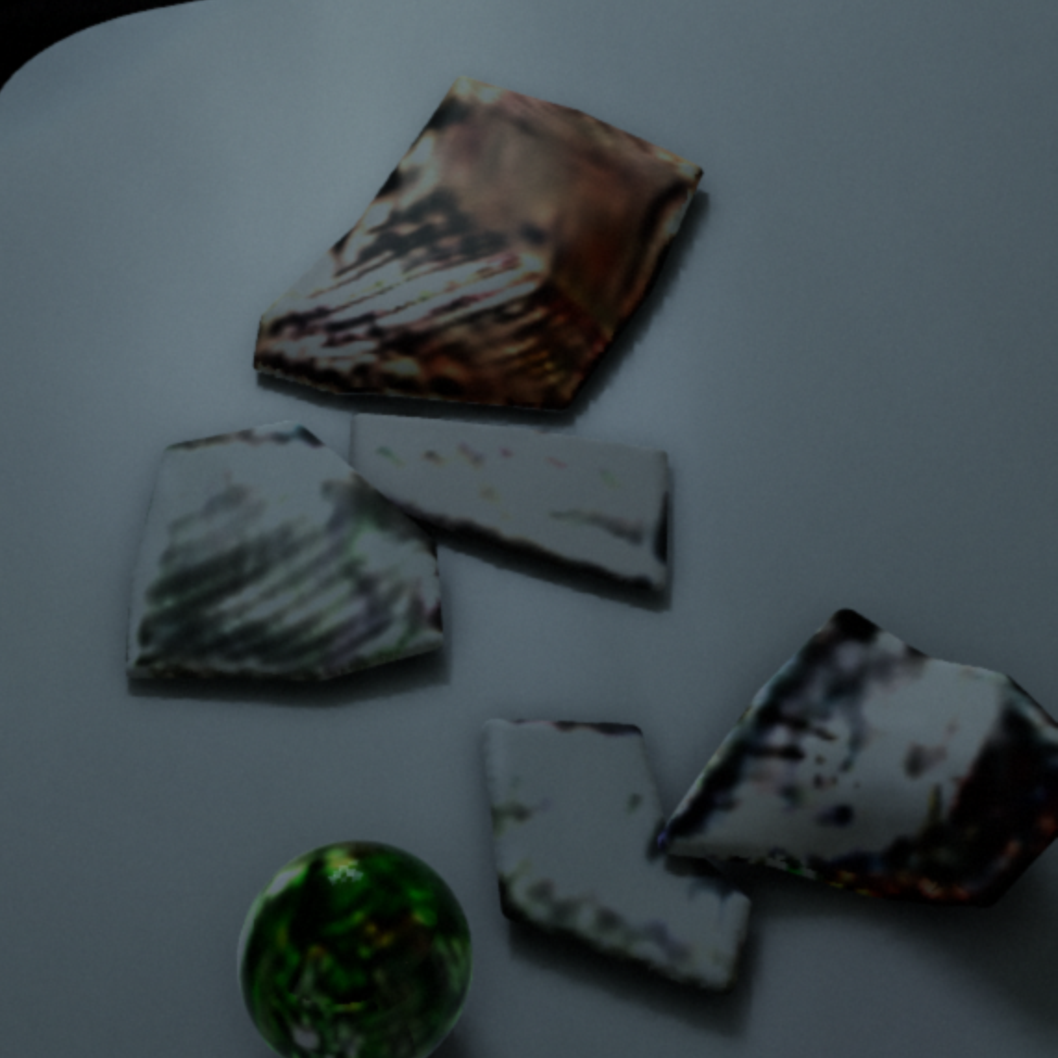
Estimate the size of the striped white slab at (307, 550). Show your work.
Actual size: about 11.3 cm
Edge pixels: (139, 547), (436, 553)
Apparent size = sqrt((436 - 139)^2 + (553 - 547)^2) = 297 px
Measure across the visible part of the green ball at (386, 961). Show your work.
Actual size: about 6.2 cm
Edge pixels: (237, 961), (472, 961)
Apparent size = 472 - 237 = 235 px
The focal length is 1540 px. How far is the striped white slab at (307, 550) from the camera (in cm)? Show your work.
Depth = focal length * actual size / apparent size = 1540 * 11.3 / 297 = 58.6 cm
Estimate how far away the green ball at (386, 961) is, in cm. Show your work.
Depth = focal length * actual size / apparent size = 1540 * 6.2 / 235 = 40.6 cm
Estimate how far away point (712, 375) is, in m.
0.609
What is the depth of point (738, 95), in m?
0.742
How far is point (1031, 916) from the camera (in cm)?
43.6
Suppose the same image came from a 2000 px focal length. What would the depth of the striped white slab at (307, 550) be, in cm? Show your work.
Depth = focal length * actual size / apparent size = 2000 * 11.3 / 297 = 76.1 cm
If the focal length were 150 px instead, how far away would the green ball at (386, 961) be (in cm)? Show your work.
Depth = focal length * actual size / apparent size = 150 * 6.2 / 235 = 4.0 cm
